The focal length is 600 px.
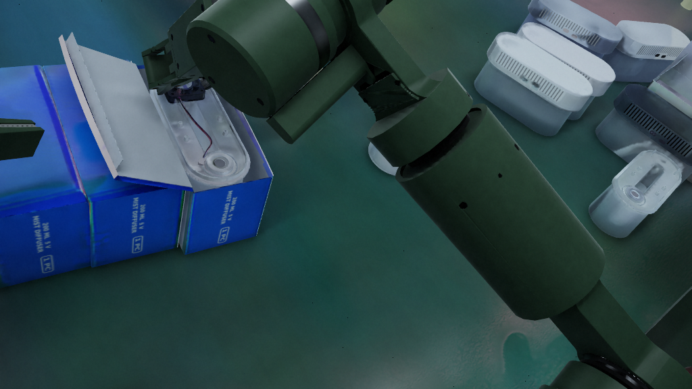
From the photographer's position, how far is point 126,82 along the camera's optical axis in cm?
58.1

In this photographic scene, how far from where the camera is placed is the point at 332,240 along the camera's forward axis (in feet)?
2.239

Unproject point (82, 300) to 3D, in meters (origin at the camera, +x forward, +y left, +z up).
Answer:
(0.552, 0.242, -0.098)

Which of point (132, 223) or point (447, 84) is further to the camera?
point (132, 223)

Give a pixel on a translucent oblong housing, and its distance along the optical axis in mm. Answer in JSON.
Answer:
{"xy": [613, 219], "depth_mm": 813}

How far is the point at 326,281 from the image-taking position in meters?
0.644

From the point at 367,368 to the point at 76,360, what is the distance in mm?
266

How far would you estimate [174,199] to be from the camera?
55.2cm

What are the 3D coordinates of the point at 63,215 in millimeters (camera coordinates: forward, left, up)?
(501, 236, -17)

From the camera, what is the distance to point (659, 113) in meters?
0.908

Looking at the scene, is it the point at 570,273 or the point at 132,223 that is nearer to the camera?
the point at 570,273

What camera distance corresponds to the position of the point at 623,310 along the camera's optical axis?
0.339 m

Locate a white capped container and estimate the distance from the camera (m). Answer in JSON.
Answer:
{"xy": [526, 98], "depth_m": 0.917}

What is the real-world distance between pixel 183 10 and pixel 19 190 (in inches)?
18.34

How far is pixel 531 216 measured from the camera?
30.9 centimetres

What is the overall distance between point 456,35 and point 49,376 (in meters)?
0.827

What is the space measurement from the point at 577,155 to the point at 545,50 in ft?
0.558

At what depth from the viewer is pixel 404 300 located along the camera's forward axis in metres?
0.658
